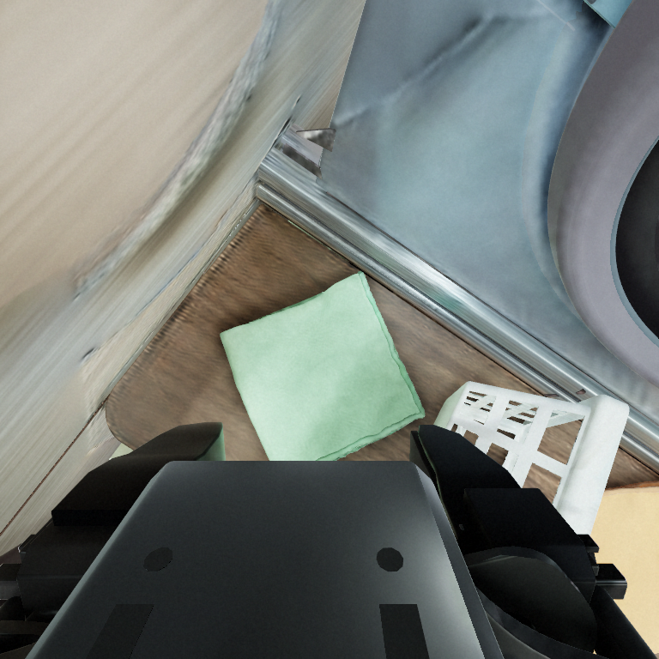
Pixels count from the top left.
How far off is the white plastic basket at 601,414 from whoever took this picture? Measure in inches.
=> 6.6 inches
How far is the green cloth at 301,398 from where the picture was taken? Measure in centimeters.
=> 22.9 centimeters
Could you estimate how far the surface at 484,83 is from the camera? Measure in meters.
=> 0.123 meters
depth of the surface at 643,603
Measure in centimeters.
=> 24.9 centimeters
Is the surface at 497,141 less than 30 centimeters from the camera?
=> Yes
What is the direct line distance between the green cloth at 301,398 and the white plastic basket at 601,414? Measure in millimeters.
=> 152 millimeters
